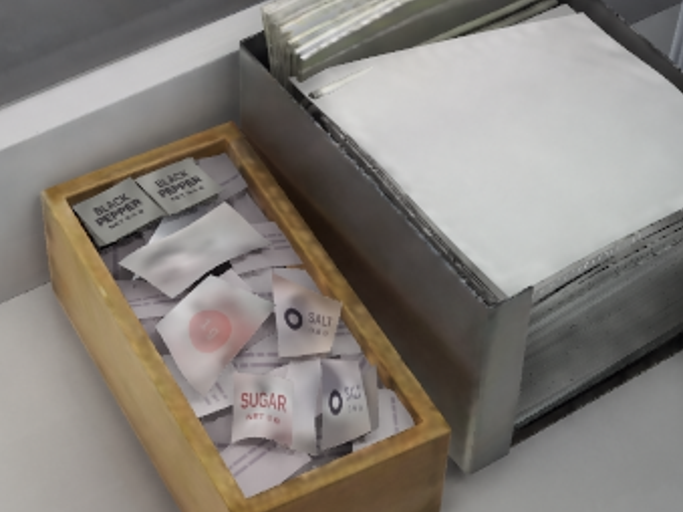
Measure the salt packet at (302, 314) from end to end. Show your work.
Physical size ~ 2.5 cm
Edge pixels: (276, 314), (340, 314)
Apparent size = 340 - 276 = 64 px
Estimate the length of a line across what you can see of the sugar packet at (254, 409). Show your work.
Physical size ~ 2.1 cm
Edge pixels: (233, 408), (291, 411)
Apparent size = sqrt((291 - 233)**2 + (411 - 408)**2) = 58 px
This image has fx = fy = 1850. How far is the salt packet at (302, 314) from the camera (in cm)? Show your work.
Depth = focal length * physical size / apparent size = 1850 * 2.5 / 64 = 72.3 cm
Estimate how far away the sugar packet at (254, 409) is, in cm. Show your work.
Depth = focal length * physical size / apparent size = 1850 * 2.1 / 58 = 67.0 cm
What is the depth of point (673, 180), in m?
0.70
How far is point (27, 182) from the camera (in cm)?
75.4
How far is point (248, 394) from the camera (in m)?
0.69
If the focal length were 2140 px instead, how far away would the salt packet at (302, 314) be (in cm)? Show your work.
Depth = focal length * physical size / apparent size = 2140 * 2.5 / 64 = 83.6 cm
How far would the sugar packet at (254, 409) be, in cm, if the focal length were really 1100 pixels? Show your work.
Depth = focal length * physical size / apparent size = 1100 * 2.1 / 58 = 39.8 cm
